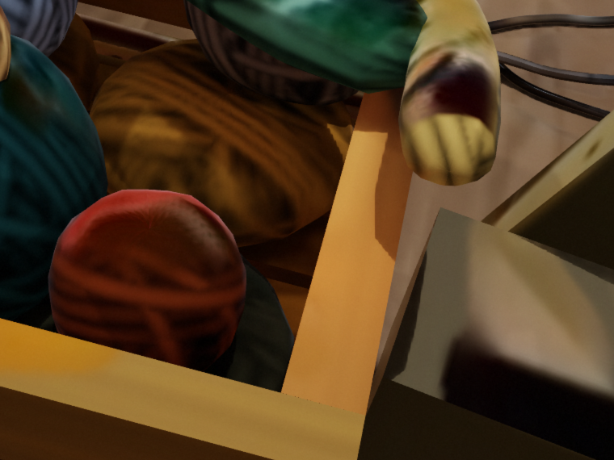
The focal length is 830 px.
The distance between the camera and the dark cable at (531, 68) comes out to 36.6 cm.
The direct distance between the dark cable at (531, 68) and the point at (355, 192) works out to 21.9 cm.
The point at (447, 112) appears at a camera distance of 15.1 cm.
